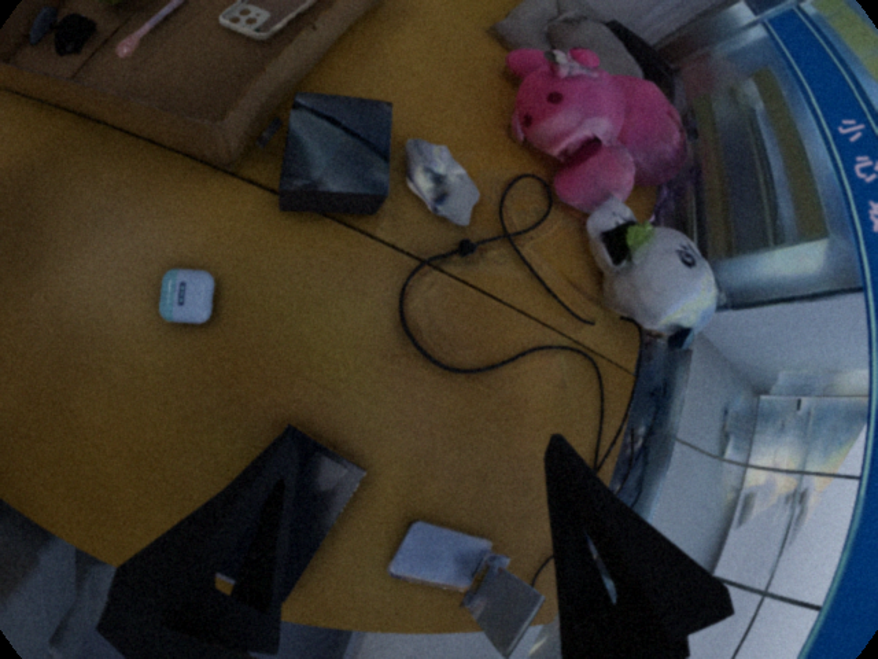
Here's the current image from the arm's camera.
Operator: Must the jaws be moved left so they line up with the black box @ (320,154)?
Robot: Yes.
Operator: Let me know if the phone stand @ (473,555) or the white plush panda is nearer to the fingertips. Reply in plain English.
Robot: Closer one's the phone stand.
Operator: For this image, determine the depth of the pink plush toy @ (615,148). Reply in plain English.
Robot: That's 385 mm.
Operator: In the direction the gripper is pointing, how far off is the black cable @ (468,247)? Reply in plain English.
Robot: 258 mm ahead.
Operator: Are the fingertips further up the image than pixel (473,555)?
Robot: Yes.
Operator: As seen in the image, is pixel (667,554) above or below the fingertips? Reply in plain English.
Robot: Pixel (667,554) appears below the fingertips in the image.
